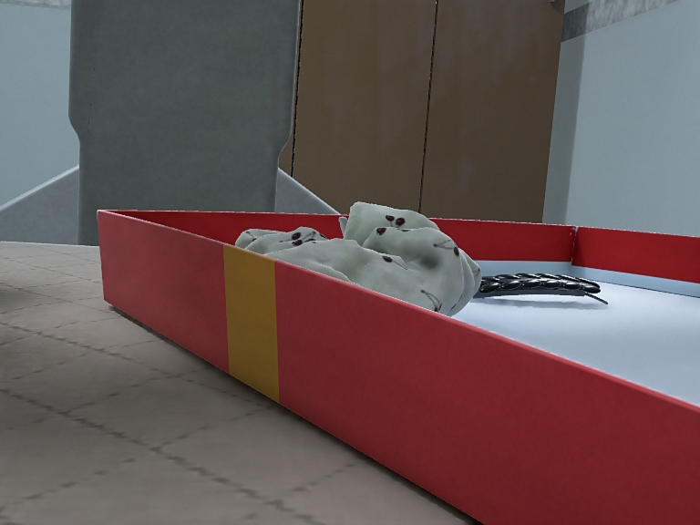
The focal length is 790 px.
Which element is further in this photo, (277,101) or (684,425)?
(277,101)

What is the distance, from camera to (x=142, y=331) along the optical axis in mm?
263

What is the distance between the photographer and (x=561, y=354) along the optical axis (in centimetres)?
23.6

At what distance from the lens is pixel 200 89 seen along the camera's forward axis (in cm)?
65.7

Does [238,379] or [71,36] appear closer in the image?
[238,379]

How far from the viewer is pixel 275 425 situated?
178mm

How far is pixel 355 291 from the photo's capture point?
15.4cm

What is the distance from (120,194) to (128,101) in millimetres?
77

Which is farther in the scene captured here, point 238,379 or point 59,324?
point 59,324

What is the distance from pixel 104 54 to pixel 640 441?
0.619 metres

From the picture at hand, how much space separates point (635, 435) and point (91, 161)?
24.08 inches

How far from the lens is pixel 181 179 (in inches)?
26.14

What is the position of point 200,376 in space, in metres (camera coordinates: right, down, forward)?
(-0.040, 0.031, 0.213)

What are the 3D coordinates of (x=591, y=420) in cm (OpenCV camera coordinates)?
(3.3, 2.2, 10.8)

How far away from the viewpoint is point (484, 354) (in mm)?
125

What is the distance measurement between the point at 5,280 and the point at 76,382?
0.158 m

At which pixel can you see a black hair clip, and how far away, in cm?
(491,288), 32.0 cm

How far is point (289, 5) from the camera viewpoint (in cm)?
65.9
